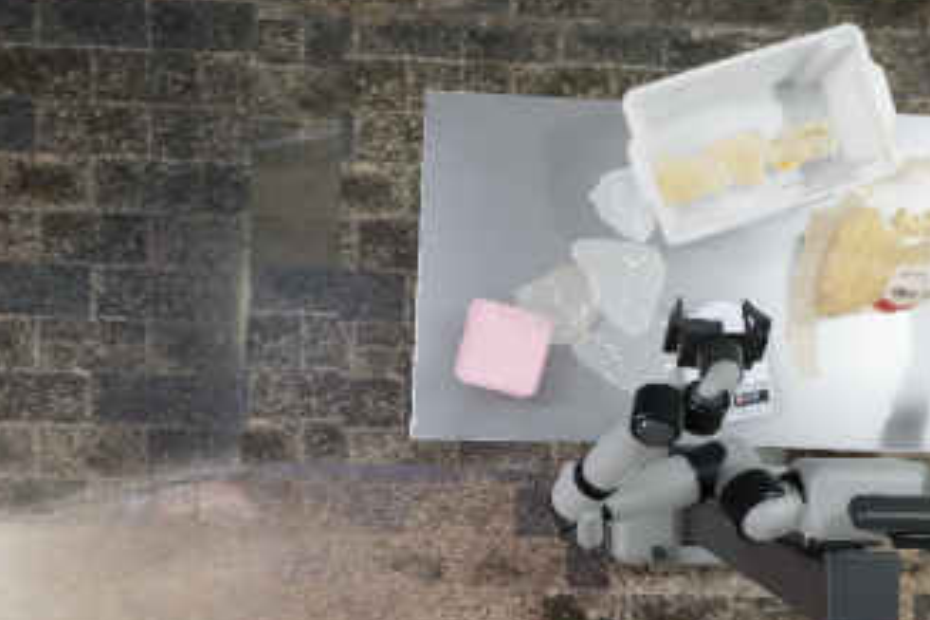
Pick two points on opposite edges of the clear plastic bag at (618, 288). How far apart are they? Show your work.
True size ≈ 15.5 cm
Opposite edges: (618, 241), (618, 326)
Apparent size = 326 − 241 = 85 px
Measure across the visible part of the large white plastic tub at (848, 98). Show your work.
True size ≈ 46.6 cm
Opposite edges: (634, 173), (889, 93)
Apparent size = √((889 − 634)² + (173 − 93)²) = 267 px
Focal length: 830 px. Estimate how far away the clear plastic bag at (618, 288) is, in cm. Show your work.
Distance from the camera = focal length × true size / apparent size = 830 × 15.5 / 85 = 151.4 cm
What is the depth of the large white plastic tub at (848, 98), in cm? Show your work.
Distance from the camera = focal length × true size / apparent size = 830 × 46.6 / 267 = 144.9 cm
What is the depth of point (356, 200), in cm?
239.0
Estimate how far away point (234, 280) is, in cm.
237.6
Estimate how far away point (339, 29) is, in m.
2.377
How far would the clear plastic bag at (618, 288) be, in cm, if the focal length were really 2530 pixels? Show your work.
Distance from the camera = focal length × true size / apparent size = 2530 × 15.5 / 85 = 461.4 cm
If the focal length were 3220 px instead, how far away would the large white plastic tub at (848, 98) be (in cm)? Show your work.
Distance from the camera = focal length × true size / apparent size = 3220 × 46.6 / 267 = 562.0 cm
